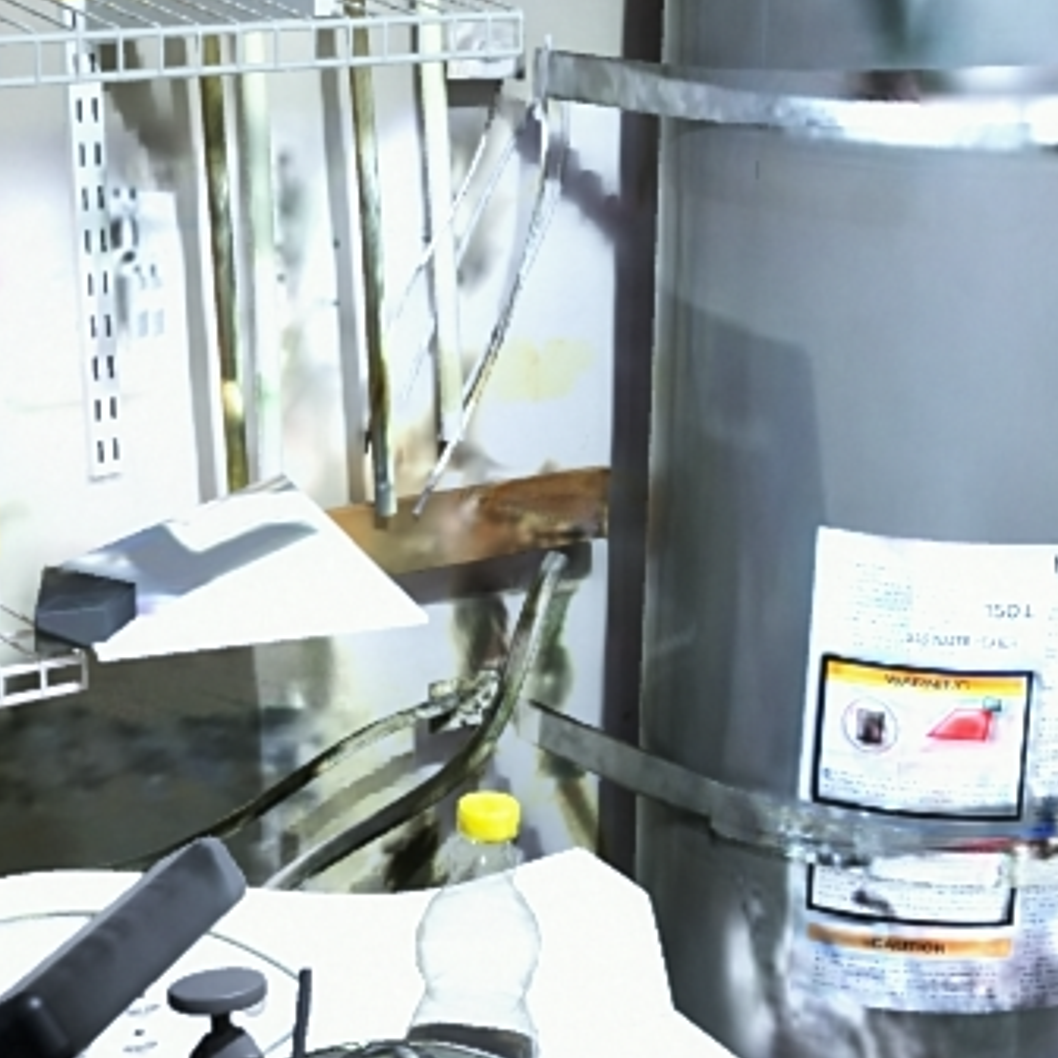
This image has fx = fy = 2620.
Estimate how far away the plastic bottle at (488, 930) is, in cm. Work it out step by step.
Real size ≈ 7.3 cm
Edges: (419, 924), (540, 936)
Size in the image = √((540 - 419)² + (936 - 924)²) = 122 px
Depth = focal length · real size / size in the image = 2620 · 7.3 / 122 = 156.8 cm
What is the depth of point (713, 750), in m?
1.983
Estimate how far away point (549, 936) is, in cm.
180.7
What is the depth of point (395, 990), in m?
1.737
